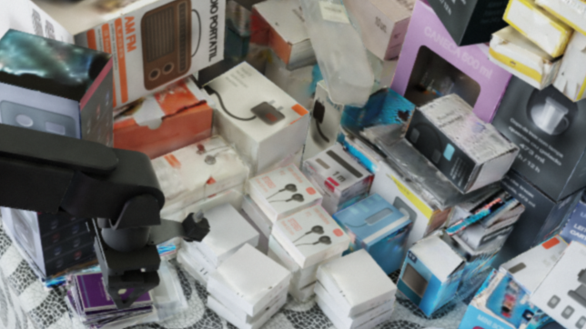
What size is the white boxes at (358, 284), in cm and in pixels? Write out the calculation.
Actual size ≈ 7.9 cm
Edge pixels: (338, 258), (375, 306)
Size in the image = √((375 - 338)² + (306 - 258)²) = 61 px
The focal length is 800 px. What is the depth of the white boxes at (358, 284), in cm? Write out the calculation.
Distance from the camera = focal length × actual size / size in the image = 800 × 7.9 / 61 = 103.6 cm
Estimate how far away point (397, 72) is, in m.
1.130
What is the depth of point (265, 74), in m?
1.234
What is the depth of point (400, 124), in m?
1.106
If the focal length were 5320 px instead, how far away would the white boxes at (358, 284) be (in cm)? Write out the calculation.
Distance from the camera = focal length × actual size / size in the image = 5320 × 7.9 / 61 = 689.0 cm
